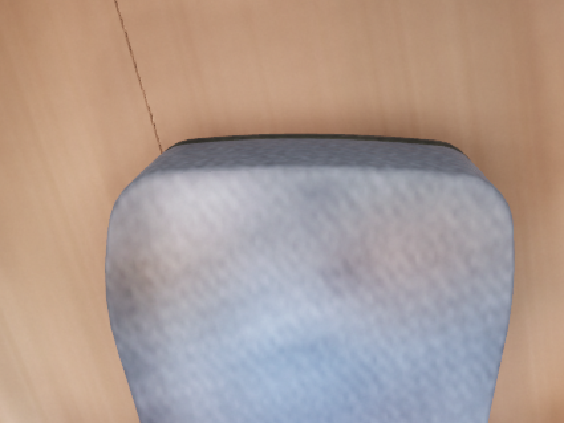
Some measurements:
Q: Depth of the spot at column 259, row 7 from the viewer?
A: 133 mm
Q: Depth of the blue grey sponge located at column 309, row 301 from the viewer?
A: 118 mm
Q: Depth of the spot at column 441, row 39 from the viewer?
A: 133 mm
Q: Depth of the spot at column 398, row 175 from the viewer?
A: 110 mm
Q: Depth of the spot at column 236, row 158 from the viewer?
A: 117 mm
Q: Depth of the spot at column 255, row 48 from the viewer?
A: 136 mm
